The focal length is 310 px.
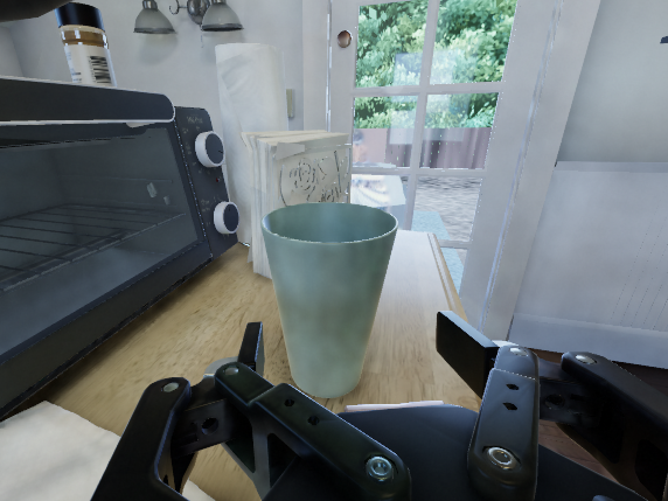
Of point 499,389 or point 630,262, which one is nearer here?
point 499,389

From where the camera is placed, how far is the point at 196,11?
4.273 feet

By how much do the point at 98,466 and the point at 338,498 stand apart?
0.592 feet

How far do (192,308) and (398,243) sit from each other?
33.1cm

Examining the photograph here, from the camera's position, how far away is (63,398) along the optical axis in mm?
210

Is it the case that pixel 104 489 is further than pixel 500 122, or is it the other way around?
pixel 500 122

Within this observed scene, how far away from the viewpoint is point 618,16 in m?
1.180

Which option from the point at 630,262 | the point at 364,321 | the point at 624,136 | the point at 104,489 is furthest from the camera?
the point at 630,262

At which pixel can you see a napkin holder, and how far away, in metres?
(290, 180), 0.352 metres

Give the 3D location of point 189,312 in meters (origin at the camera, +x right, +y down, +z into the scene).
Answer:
(-0.157, 0.066, 0.316)

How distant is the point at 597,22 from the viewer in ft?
3.915

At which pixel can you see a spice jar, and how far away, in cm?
(96, 58), 30.5 cm

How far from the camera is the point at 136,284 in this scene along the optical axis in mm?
264

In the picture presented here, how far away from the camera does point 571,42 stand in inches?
47.61

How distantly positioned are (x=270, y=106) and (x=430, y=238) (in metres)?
0.334

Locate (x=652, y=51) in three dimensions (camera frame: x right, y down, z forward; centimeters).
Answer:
(110.3, -70.5, 120.8)

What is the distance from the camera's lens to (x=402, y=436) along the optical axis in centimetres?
8.3

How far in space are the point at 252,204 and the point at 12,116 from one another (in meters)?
0.225

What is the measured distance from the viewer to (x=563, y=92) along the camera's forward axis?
50.11 inches
